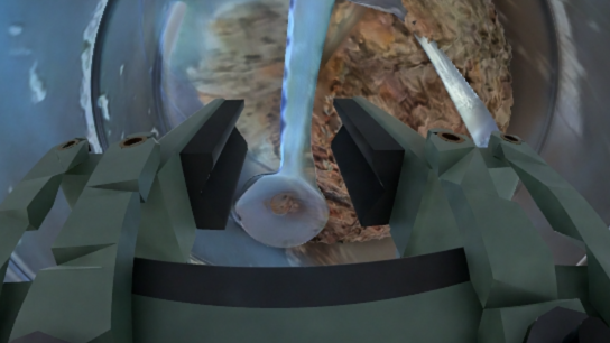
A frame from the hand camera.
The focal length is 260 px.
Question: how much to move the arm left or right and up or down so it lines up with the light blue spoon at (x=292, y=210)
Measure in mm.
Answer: right by 3 mm, then down by 89 mm

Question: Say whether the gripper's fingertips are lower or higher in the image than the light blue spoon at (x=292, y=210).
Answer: higher

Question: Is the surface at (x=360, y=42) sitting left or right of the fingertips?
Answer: right

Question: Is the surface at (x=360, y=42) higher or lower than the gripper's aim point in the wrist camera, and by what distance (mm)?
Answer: up by 33 mm

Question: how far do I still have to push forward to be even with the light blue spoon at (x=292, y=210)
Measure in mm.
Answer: 62 mm

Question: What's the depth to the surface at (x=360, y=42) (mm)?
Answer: 124 mm

